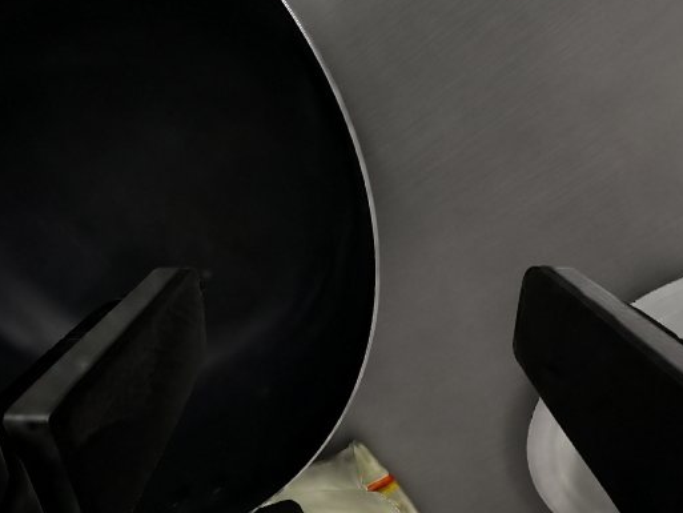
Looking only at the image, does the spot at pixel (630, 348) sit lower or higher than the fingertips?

Lower

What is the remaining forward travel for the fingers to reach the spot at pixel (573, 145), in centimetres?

12.9

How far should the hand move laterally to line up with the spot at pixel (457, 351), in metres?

0.073 right

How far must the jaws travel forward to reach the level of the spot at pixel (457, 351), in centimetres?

12.7

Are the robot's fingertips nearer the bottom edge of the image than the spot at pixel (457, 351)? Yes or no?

No

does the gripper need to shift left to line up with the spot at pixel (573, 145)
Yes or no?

No

